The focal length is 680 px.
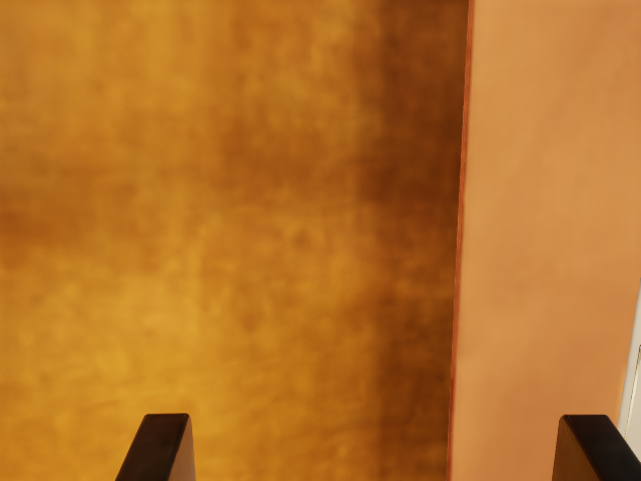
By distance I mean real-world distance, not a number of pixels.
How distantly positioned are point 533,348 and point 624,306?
0.085 ft

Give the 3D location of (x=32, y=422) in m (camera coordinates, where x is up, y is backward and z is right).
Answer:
(-0.046, -0.171, -0.072)

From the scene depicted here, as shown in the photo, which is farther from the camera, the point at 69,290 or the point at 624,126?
the point at 69,290

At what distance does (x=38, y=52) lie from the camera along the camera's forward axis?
0.474 ft

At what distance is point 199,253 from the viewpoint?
0.173m

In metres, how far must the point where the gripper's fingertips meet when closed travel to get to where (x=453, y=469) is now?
0.050

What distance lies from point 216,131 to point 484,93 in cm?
6.7

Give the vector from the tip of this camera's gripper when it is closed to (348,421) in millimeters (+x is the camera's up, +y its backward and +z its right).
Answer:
(-21, -98, 1)

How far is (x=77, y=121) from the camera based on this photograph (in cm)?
15.2

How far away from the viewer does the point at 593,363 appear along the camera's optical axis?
0.160 m

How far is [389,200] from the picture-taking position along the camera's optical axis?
18.9cm

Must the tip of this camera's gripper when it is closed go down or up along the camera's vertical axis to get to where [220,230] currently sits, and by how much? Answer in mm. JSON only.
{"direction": "up", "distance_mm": 38}

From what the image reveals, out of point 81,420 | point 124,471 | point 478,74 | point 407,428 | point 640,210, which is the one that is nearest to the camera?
point 124,471

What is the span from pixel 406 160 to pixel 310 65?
3.9cm

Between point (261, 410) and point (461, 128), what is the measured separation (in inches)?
3.86

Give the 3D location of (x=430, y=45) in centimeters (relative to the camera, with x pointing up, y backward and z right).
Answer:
(5.1, -17.9, 2.9)

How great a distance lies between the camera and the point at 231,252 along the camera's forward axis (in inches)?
6.94

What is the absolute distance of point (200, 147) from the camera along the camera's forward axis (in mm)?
164

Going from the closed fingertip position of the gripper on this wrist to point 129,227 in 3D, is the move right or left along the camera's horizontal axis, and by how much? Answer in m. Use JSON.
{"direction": "left", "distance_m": 0.054}

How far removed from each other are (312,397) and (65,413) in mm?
69

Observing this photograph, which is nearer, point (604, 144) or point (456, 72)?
point (604, 144)

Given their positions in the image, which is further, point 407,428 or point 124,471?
point 407,428

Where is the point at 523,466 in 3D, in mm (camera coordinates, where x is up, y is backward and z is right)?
(-54, -162, 48)

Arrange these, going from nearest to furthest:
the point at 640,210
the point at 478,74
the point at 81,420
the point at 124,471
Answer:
the point at 124,471
the point at 478,74
the point at 640,210
the point at 81,420

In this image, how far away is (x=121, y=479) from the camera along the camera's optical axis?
3.46 inches

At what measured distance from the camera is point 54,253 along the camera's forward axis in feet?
0.522

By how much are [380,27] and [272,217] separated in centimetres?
5.6
